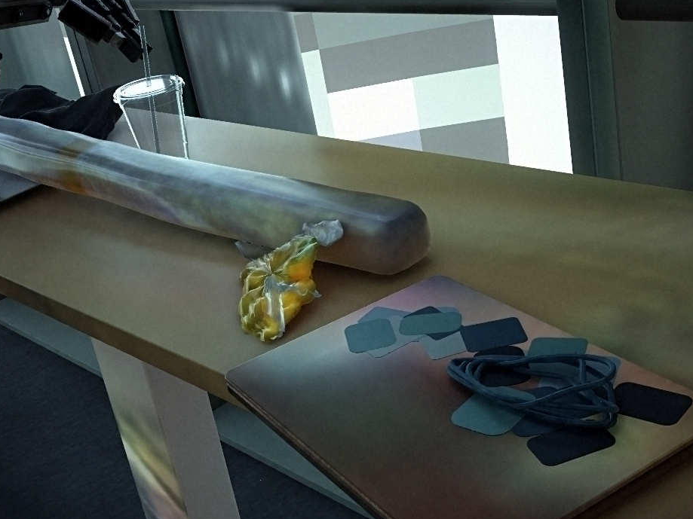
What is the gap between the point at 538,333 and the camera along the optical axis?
0.774m

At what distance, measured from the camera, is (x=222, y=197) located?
3.431ft

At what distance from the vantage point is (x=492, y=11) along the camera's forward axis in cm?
118.1

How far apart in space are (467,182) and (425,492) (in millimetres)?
548

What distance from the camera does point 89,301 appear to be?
1.016 meters

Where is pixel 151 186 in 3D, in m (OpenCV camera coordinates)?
(-0.215, -0.081, 1.122)

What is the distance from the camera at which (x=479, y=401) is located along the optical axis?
70.5cm

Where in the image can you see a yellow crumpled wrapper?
[276, 286]

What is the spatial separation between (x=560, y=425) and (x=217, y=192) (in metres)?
0.507

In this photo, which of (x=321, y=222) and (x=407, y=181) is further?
(x=407, y=181)

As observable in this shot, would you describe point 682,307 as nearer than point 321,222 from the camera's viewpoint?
Yes

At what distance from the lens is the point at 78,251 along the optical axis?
3.766 ft

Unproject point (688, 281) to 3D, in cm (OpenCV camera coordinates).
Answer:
(27.7, 1.8, 83.6)

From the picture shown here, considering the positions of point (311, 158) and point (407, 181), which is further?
point (311, 158)

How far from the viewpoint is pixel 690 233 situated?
91.3 cm

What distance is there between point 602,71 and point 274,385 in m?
0.534

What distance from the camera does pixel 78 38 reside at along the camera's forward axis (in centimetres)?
183.5

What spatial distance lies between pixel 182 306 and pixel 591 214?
0.400 metres

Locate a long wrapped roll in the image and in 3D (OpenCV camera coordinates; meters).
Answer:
(309,209), at (-0.035, -0.048, 0.970)
